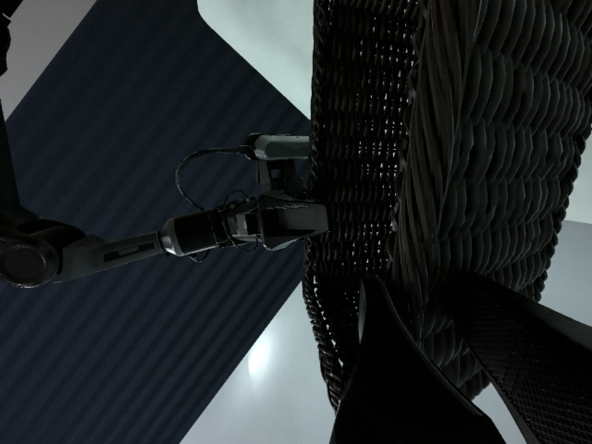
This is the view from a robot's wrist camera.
For this image, determine the depth of the spot at (24, 265).
Answer:
33.3 centimetres
what is distance of the spot at (288, 395) to the camera
Answer:
64.7 centimetres
which one closer to camera, the spot at (350, 157) or the spot at (493, 277)?
Answer:
The spot at (493, 277)
The spot at (387, 134) is how far from the spot at (506, 353)?
Answer:
19.5 centimetres
What's the distance to the spot at (387, 134) from the camera position?
Answer:
24.3 centimetres
I need the depth offset of the spot at (166, 302) relative to the spot at (506, 353), please.
Answer:
136.4 centimetres
